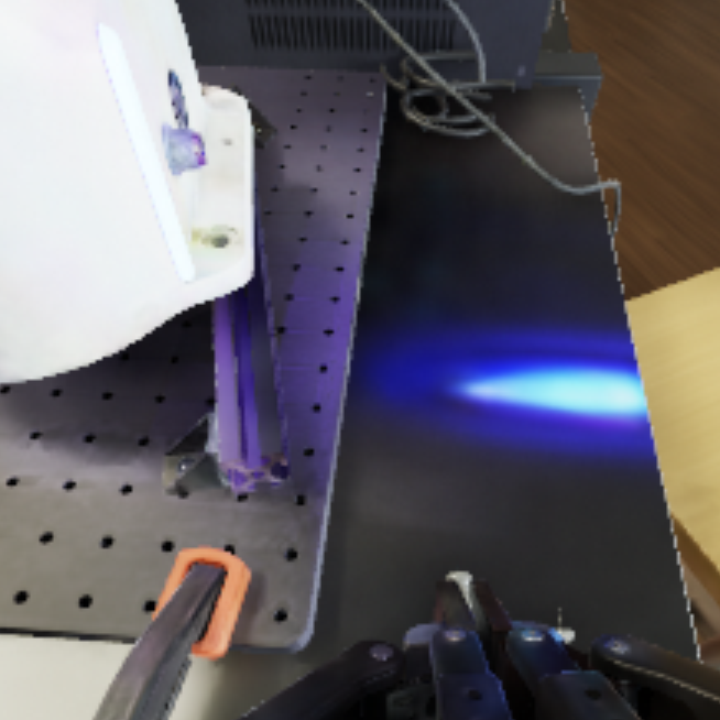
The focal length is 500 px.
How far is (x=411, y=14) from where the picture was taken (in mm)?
477

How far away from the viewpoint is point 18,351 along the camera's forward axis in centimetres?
19.8

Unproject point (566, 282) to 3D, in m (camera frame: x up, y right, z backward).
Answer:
(0.030, 0.125, -0.325)

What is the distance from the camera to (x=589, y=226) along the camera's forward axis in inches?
14.34

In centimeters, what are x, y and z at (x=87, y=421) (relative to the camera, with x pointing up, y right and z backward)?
(-3.9, -12.7, -24.2)

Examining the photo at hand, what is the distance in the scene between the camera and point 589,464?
0.751 feet

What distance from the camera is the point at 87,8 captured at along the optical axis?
18.7 cm

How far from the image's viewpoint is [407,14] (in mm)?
478

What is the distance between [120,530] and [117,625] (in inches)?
1.62

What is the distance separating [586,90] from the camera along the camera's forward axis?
50.6cm

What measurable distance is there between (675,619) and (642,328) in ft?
1.565

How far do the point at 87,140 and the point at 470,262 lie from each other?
21.6 centimetres

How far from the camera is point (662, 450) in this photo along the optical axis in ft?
1.544

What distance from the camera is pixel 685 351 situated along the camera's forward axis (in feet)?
1.851

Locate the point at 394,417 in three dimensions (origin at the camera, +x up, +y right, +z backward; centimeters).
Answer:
(-4.0, 1.8, -25.3)

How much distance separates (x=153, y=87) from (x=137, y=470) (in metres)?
0.147
